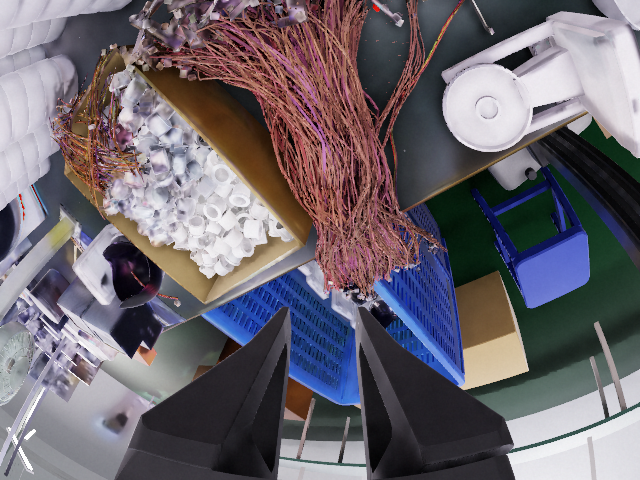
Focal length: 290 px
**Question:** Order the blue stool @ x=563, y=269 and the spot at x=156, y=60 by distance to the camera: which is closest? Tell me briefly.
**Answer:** I'd say the spot at x=156, y=60.

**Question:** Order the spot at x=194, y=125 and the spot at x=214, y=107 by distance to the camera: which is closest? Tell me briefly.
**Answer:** I'd say the spot at x=194, y=125.

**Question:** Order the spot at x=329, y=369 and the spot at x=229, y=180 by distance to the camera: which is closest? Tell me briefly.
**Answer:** I'd say the spot at x=229, y=180.

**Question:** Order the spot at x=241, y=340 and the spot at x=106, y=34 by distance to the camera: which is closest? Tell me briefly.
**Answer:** I'd say the spot at x=106, y=34.

